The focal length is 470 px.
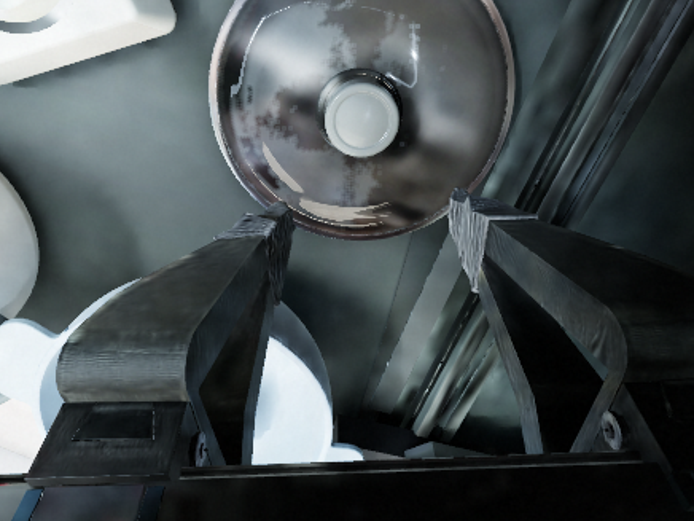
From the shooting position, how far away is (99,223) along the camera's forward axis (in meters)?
0.210

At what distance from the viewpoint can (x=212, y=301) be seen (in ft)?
0.264

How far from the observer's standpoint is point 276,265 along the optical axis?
0.123 m

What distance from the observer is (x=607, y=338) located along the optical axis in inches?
2.80

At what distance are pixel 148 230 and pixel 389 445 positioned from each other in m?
0.157

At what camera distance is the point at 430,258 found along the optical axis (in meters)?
0.224

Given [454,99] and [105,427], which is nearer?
[105,427]

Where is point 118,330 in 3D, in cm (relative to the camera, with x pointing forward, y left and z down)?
(7.2, 3.5, 1.0)

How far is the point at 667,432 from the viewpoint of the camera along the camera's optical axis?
0.064 meters

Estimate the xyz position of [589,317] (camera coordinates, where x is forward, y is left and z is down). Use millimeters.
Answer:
(75, -38, 9)

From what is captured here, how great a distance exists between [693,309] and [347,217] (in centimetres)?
14.2

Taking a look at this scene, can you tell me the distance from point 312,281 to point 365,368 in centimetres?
6.1

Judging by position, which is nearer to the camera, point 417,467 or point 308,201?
point 417,467

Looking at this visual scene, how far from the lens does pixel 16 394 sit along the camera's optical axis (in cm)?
18.8

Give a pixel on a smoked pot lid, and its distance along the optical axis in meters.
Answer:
(368, 93), 0.156 meters

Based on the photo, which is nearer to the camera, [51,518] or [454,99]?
[51,518]

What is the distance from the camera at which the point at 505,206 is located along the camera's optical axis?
11.8 centimetres

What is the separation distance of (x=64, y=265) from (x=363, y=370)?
15.8 cm
